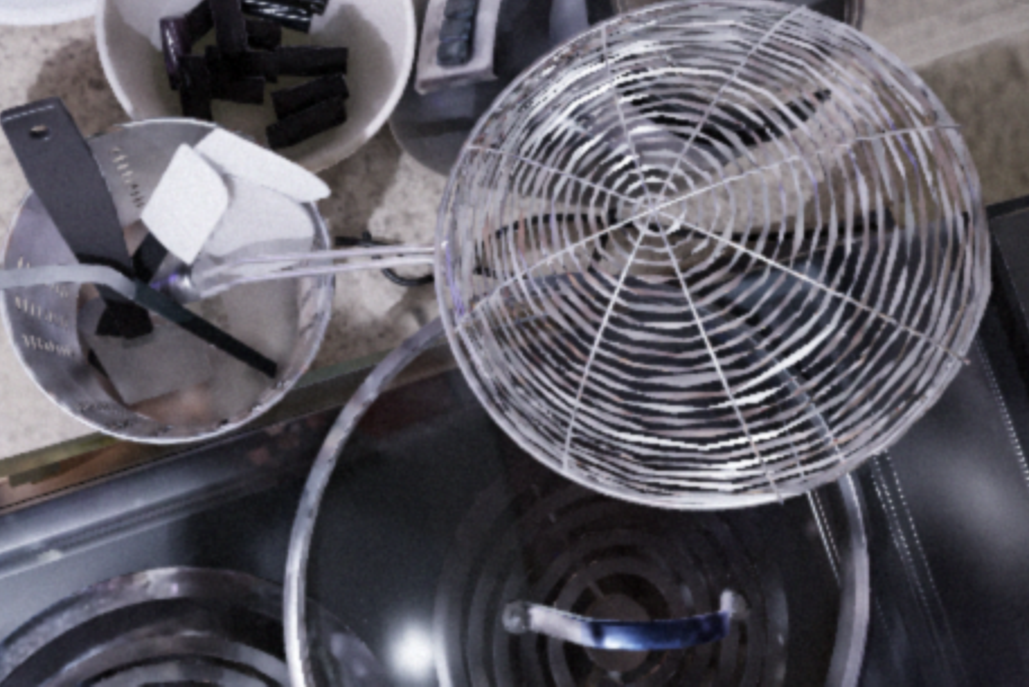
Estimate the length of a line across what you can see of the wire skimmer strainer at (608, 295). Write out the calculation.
Actual size ≈ 13.9 cm
Endpoints: (497, 99), (728, 508)
Apparent size = sqrt((728 - 497)^2 + (508 - 99)^2) = 470 px
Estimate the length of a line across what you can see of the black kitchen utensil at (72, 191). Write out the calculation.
Actual size ≈ 2.4 cm
Endpoints: (42, 207), (103, 176)
Apparent size = sqrt((103 - 42)^2 + (207 - 176)^2) = 68 px
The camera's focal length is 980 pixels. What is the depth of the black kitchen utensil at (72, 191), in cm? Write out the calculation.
Distance from the camera = focal length * actual size / apparent size = 980 * 2.4 / 68 = 34.6 cm
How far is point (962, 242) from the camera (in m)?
0.247
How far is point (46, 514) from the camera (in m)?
0.444
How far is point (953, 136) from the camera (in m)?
0.259
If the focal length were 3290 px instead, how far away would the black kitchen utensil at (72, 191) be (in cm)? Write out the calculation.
Distance from the camera = focal length * actual size / apparent size = 3290 * 2.4 / 68 = 116.1 cm
